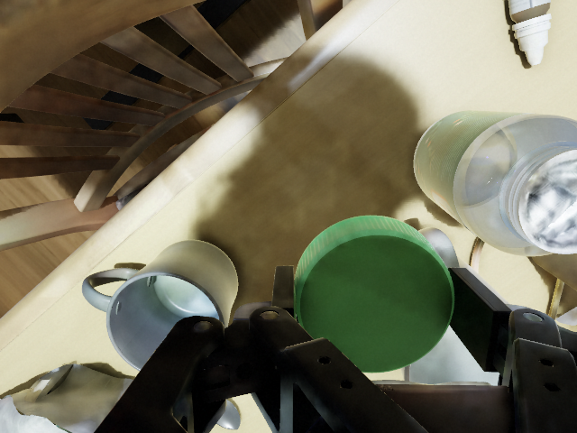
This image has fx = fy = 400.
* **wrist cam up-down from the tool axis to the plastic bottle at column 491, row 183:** up 3.2 centimeters
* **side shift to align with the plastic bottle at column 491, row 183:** right 7.3 centimeters
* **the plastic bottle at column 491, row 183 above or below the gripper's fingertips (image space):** above
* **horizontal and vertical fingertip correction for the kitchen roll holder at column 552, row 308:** right 20.4 centimeters / down 10.5 centimeters
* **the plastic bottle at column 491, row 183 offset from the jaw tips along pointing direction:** 5.2 centimeters
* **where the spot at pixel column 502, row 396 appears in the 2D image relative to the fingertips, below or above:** below
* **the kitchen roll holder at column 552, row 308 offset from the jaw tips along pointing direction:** 17.2 centimeters
